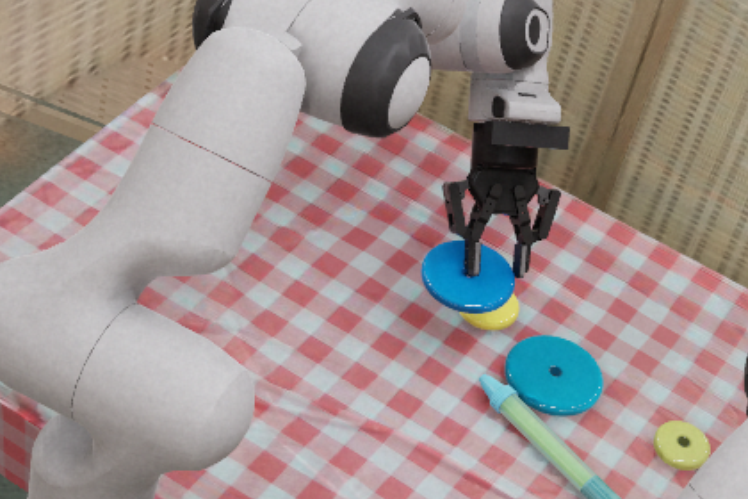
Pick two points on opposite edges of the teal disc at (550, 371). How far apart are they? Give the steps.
Real span ≈ 11.7 cm
Edge pixels: (520, 341), (588, 409)
Span in the image = sqrt((588 - 520)^2 + (409 - 341)^2) = 96 px
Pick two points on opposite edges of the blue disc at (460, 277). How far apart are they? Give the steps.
Real span ≈ 10.7 cm
Edge pixels: (422, 277), (514, 277)
Span in the image = 514 - 422 = 92 px
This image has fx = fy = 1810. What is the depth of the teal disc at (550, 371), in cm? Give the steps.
Distance = focal length * real span / span in the image = 1810 * 11.7 / 96 = 220.6 cm
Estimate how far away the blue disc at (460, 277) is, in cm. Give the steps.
Distance = focal length * real span / span in the image = 1810 * 10.7 / 92 = 210.5 cm
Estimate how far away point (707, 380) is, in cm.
217.0
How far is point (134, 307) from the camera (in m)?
1.487
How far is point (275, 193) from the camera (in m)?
2.201
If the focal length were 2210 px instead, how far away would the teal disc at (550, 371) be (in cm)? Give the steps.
Distance = focal length * real span / span in the image = 2210 * 11.7 / 96 = 269.3 cm
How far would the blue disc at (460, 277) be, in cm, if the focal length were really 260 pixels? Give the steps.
Distance = focal length * real span / span in the image = 260 * 10.7 / 92 = 30.2 cm
